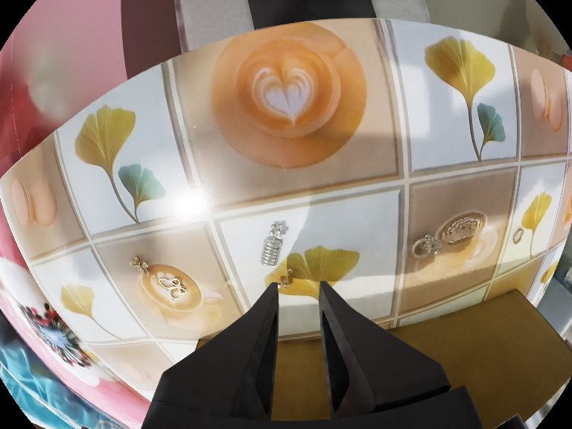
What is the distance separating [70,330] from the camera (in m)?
0.150

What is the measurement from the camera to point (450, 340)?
118 mm

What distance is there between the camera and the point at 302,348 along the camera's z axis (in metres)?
0.141

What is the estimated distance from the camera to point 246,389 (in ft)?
0.134

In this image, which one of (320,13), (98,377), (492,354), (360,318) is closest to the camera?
(360,318)

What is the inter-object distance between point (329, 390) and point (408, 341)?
3.58 inches

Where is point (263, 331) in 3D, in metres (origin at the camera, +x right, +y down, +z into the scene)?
(-0.007, 0.036, 0.064)

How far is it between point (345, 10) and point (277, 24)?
112mm

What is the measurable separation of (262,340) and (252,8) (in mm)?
406

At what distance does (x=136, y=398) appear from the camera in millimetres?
216

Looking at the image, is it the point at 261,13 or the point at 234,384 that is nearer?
the point at 234,384

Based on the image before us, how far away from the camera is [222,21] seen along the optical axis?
0.260m

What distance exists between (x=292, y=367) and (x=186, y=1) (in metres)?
0.508

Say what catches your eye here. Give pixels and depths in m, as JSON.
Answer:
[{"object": "silver hair clip", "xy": [278, 235], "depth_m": 0.110}]

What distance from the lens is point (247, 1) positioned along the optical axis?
24.5 cm

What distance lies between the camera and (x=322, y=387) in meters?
0.109

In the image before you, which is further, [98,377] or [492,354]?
[98,377]

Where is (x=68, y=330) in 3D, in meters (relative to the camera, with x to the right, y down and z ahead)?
(-0.249, 0.133, 0.149)
